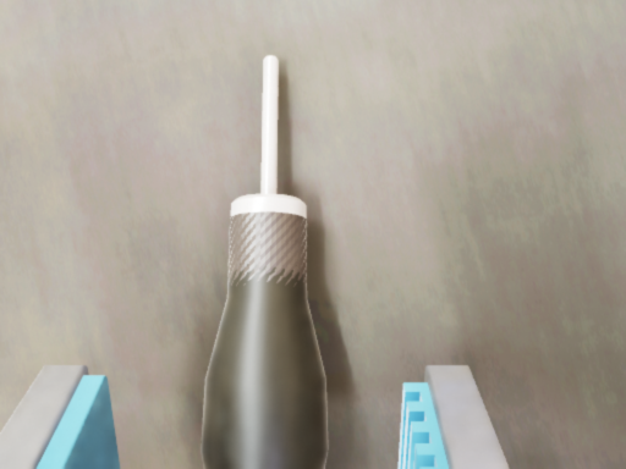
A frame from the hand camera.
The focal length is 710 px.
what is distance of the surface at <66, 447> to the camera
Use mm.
~82 mm
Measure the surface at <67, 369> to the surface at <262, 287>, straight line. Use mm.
~36 mm
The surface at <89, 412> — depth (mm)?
~88 mm
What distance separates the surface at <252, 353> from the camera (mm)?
~116 mm
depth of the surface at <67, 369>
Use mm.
~95 mm
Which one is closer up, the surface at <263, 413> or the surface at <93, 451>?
The surface at <93, 451>
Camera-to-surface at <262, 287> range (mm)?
~120 mm
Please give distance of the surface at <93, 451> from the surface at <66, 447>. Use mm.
~8 mm
